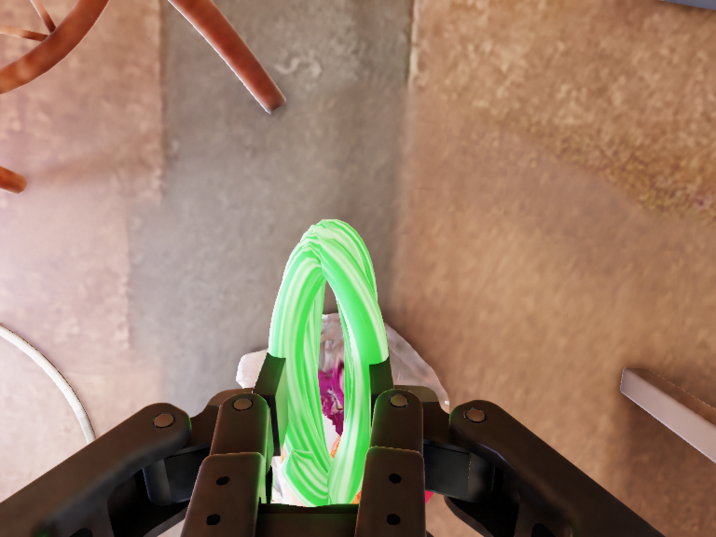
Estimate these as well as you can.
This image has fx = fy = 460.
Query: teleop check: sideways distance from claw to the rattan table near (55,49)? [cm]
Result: 17.5 to the left
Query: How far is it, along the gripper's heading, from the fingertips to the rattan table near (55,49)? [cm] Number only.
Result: 16.5
